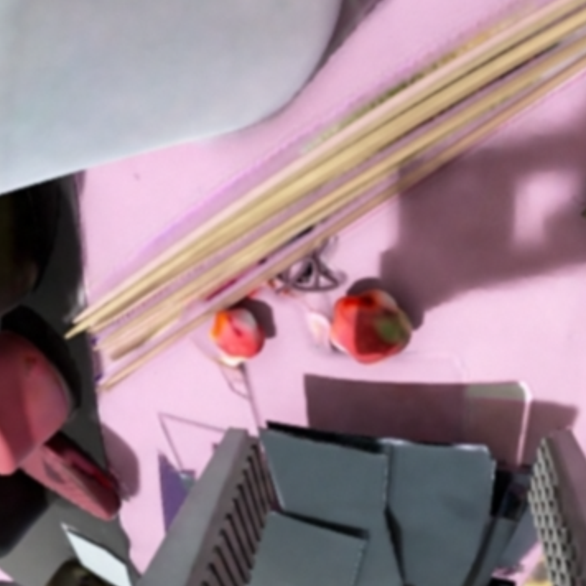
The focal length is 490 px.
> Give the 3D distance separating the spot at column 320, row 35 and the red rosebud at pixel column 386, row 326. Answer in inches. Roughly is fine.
3 inches.
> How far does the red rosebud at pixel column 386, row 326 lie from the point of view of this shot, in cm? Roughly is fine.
15 centimetres.
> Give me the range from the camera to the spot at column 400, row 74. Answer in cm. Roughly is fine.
13 centimetres.
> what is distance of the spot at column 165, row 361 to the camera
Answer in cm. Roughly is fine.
20 centimetres.
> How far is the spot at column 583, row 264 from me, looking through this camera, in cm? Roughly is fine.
13 centimetres.
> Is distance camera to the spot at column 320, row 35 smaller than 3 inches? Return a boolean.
False
